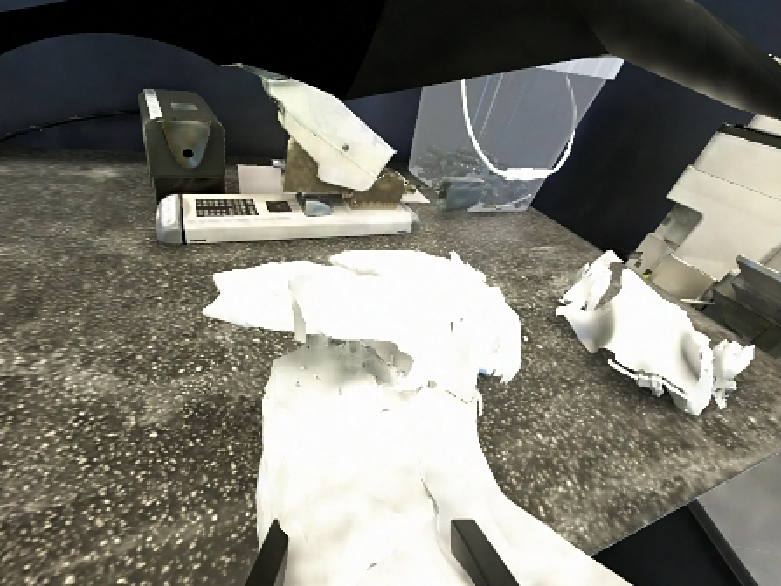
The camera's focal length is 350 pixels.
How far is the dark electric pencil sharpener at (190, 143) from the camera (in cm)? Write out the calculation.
Real size: about 8.1 cm
Edge pixels: (145, 150), (223, 139)
Size in the image = sqrt((223 - 145)^2 + (150 - 139)^2) = 79 px
Depth = focal length * real size / size in the image = 350 * 8.1 / 79 = 35.9 cm
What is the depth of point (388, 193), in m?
0.44
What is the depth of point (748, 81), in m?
0.03
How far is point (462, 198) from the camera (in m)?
0.48
